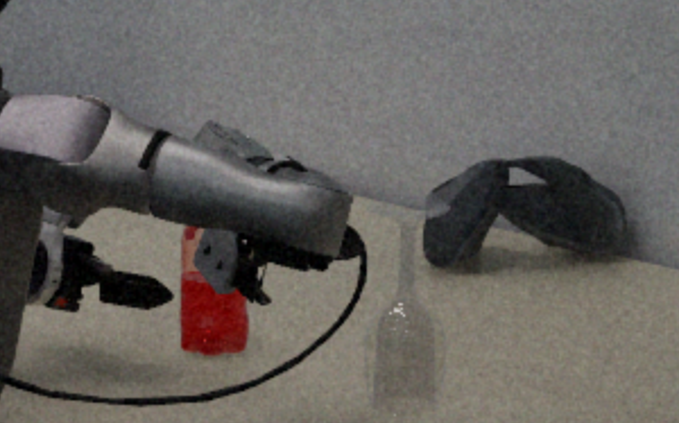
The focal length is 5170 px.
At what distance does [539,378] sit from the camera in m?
4.462

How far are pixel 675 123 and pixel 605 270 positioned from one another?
15.2 cm

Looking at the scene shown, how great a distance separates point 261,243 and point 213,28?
1264 millimetres

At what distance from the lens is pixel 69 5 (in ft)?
17.470

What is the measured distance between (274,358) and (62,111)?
588mm

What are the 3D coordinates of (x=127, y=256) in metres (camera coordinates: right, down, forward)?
(-0.198, 0.042, 4.838)

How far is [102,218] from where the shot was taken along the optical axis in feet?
16.328

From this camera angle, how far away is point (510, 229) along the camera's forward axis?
4979 mm

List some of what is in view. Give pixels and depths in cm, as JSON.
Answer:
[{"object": "wine glass", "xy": [410, 378], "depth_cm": 433.0}]

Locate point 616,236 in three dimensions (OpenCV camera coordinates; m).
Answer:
(0.259, 0.023, 4.836)

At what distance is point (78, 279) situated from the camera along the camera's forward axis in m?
4.419

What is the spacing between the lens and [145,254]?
15.902ft

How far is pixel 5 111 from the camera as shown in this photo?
3.995 metres

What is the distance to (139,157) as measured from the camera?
12.974ft
